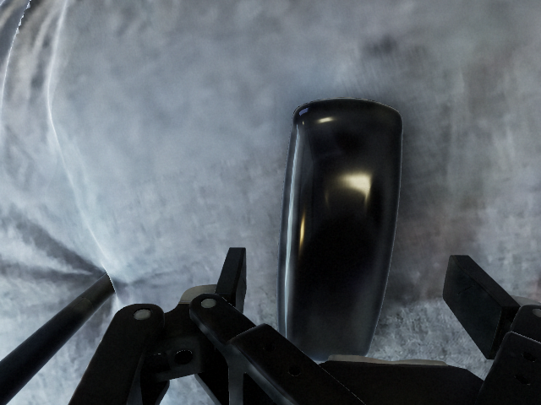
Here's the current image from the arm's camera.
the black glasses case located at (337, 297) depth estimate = 20.1 cm
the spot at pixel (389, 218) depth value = 18.7 cm
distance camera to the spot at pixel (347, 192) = 18.2 cm
